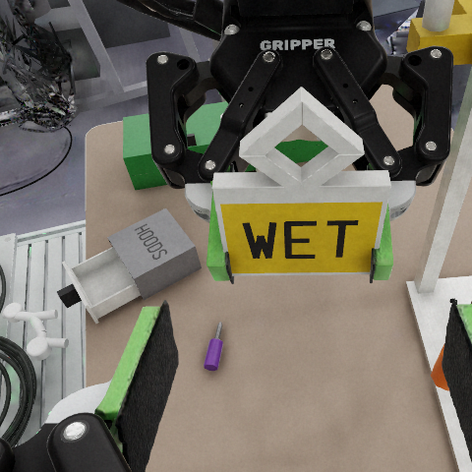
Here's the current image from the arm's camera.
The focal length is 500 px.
Input: How much lateral travel brings the tool tip in line with the purple cylinder at [218, 345]? Roughly is fine.
Output: left by 0.09 meters
Input: Looking through the gripper camera, what's the vertical distance between the gripper's aim line and the sign at [306, 202]? Roughly is fine.
Output: up by 0.02 meters
Input: Left or right of the claw is the surface at [309, 457]?
Output: right
